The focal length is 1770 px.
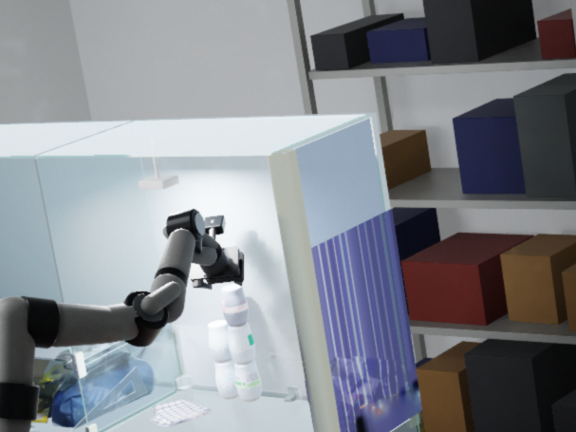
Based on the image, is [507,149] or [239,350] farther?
[507,149]

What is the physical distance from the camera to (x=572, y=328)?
5.340 meters

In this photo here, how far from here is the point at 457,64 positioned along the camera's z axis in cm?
529.5

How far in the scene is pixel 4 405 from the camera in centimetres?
304.6

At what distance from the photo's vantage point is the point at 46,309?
3.098 metres

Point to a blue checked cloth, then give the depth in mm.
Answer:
[179, 414], 3721 mm

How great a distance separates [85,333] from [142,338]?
0.131 metres

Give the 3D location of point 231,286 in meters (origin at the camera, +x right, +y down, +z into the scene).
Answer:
(-0.120, 0.148, 3.718)

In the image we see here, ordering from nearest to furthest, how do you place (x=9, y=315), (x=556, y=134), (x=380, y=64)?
(x=9, y=315), (x=556, y=134), (x=380, y=64)

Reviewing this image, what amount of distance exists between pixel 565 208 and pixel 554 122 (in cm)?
25.3

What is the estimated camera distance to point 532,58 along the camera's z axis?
517.4cm

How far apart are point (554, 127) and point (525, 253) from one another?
46.7 cm

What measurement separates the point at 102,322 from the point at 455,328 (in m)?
2.550

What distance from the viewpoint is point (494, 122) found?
5341 millimetres

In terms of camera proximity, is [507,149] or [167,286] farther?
[507,149]

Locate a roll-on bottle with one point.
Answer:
[230,299]

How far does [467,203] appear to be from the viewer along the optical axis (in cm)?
539.8

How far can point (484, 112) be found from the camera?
17.842ft

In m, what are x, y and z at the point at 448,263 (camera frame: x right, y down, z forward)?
(0.504, 0.149, 5.561)
